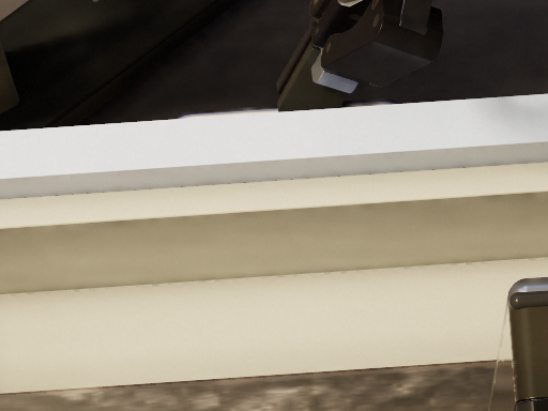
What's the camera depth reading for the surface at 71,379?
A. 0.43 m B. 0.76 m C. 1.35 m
C
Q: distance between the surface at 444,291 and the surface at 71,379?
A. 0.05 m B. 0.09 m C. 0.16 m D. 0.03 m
C
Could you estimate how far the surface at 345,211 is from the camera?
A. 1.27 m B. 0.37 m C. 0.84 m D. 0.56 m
A
